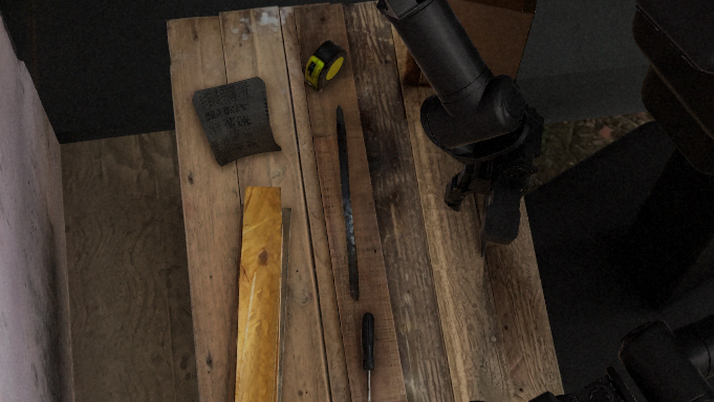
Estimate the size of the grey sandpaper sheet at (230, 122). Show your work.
Actual size ≈ 10.9 cm
Edges: (204, 130), (268, 113)
Size in the image = √((268 - 204)² + (130 - 113)²) = 66 px
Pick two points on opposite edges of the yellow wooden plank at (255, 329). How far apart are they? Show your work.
Actual size ≈ 5.6 cm
Edges: (238, 329), (276, 331)
Size in the image = √((276 - 238)² + (331 - 329)²) = 38 px
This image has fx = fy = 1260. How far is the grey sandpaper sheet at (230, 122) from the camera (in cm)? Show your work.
Depth = focal length · actual size / size in the image = 1260 · 10.9 / 66 = 208.1 cm
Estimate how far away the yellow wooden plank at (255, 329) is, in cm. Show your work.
Depth = focal length · actual size / size in the image = 1260 · 5.6 / 38 = 185.7 cm
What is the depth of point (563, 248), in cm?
263.3
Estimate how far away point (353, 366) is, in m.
1.859
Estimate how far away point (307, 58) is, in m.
2.065
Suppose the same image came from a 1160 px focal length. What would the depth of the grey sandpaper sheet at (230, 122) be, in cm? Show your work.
Depth = focal length · actual size / size in the image = 1160 · 10.9 / 66 = 191.6 cm
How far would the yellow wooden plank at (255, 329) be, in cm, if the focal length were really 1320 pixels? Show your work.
Depth = focal length · actual size / size in the image = 1320 · 5.6 / 38 = 194.5 cm
